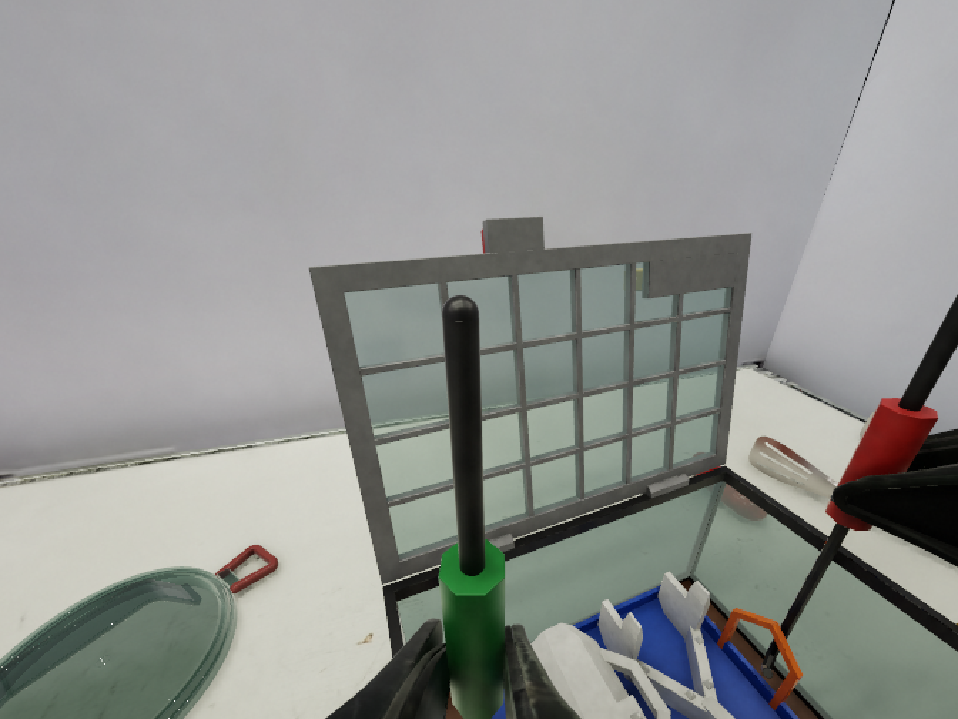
Q1. In the tool frame, what is the left/right and up/down move toward the red hook near (x=901, y=415)?
[1] 15.2 centimeters left; 3.5 centimeters up
[2] 15.2 centimeters left; 3.5 centimeters down
[3] 15.2 centimeters right; 3.5 centimeters up
[4] 15.2 centimeters right; 3.5 centimeters down
A1. 3

Q2. Is the round lid inside 74 centimeters of the manipulator's finger tips?
[1] Yes
[2] No
A2. 1

Q3. What horizontal-and-vertical displacement aligns the gripper with the grey forked toy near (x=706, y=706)?
[1] 11.6 centimeters right; 13.4 centimeters down
[2] 11.6 centimeters left; 13.4 centimeters down
[3] 11.6 centimeters right; 13.4 centimeters up
[4] 11.6 centimeters left; 13.4 centimeters up
A3. 1

